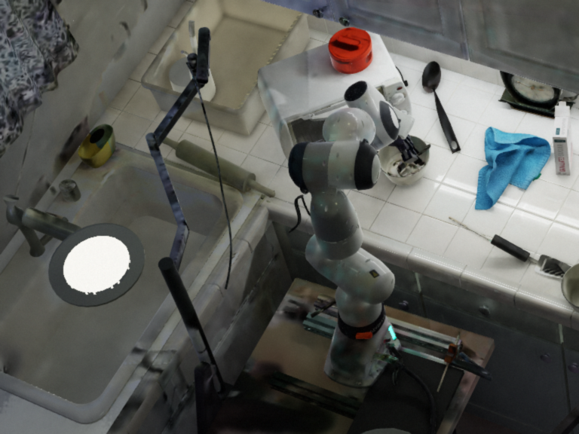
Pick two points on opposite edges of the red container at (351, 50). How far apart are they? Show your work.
True span ≈ 13.0 cm
Opposite edges: (345, 28), (357, 72)
Span in pixels = √((357 − 345)² + (72 − 28)²) = 46 px
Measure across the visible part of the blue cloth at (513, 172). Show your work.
True span ≈ 15.5 cm
Opposite edges: (482, 167), (539, 176)
Span in pixels = √((539 − 482)² + (176 − 167)²) = 58 px
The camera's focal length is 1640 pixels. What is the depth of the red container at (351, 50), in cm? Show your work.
Distance = focal length × true span / span in pixels = 1640 × 13.0 / 46 = 463.5 cm
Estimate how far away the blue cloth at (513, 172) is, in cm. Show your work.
Distance = focal length × true span / span in pixels = 1640 × 15.5 / 58 = 438.3 cm
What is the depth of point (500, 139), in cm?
447.0
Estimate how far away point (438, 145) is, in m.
4.550
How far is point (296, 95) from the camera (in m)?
4.486
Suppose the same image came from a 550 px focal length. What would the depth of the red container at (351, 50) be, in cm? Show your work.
Distance = focal length × true span / span in pixels = 550 × 13.0 / 46 = 155.4 cm
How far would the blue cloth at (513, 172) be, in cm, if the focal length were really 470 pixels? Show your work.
Distance = focal length × true span / span in pixels = 470 × 15.5 / 58 = 125.6 cm
